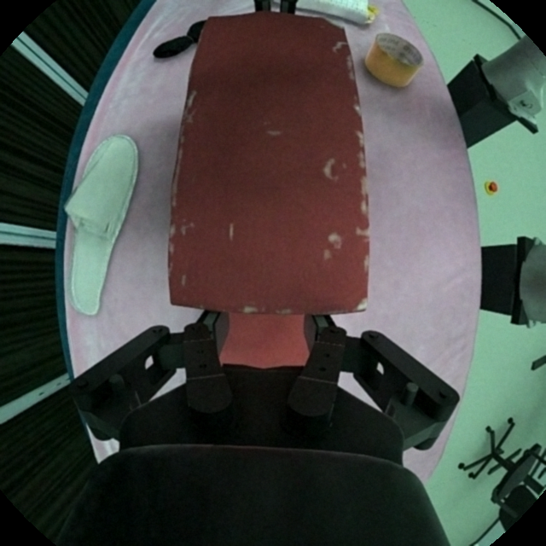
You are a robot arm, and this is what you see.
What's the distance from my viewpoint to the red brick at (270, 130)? Roughly 121 millimeters from the viewpoint.
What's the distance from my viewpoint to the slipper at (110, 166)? Roughly 263 millimeters from the viewpoint.
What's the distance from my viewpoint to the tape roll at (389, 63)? Roughly 237 millimeters from the viewpoint.
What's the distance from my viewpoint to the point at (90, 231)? Roughly 280 millimeters from the viewpoint.
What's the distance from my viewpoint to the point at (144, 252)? Roughly 286 millimeters from the viewpoint.
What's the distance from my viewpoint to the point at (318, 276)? Roughly 125 millimeters from the viewpoint.
